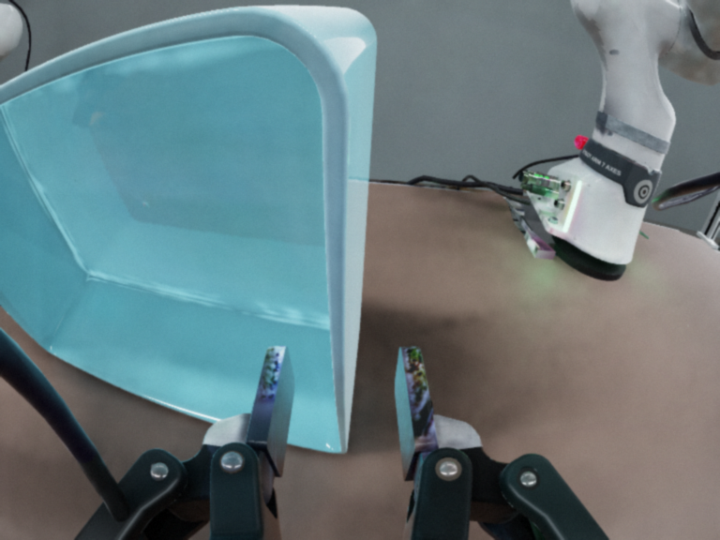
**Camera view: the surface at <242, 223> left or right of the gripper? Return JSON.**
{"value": "left"}

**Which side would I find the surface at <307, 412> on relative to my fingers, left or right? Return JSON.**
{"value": "left"}

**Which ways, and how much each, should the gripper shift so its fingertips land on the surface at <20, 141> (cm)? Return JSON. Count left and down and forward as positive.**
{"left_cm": 27.3, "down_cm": -9.1, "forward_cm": 11.5}

